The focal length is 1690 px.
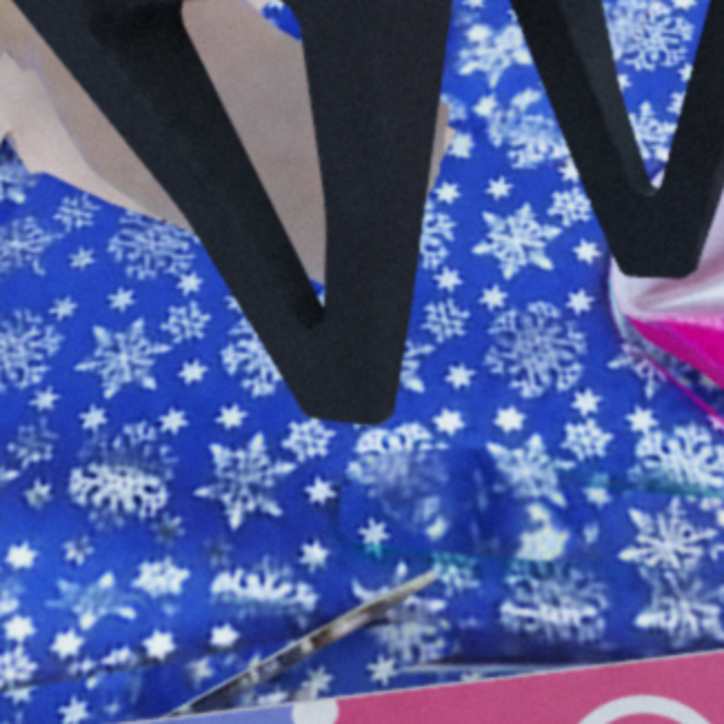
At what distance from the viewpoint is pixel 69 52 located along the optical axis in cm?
22.7

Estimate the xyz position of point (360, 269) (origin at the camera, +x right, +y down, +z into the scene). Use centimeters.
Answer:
(0.0, -1.2, 21.8)

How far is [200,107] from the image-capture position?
23.1 cm

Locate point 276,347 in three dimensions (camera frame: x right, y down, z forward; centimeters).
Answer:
(-1.2, -0.2, 23.6)

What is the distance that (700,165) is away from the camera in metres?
0.282

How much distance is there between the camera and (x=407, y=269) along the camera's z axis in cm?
22.0

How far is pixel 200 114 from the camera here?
0.231 m

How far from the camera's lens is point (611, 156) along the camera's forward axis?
29.3cm

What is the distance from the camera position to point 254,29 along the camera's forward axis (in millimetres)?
503

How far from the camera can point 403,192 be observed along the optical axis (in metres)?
0.212

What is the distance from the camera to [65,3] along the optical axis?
22.1 cm
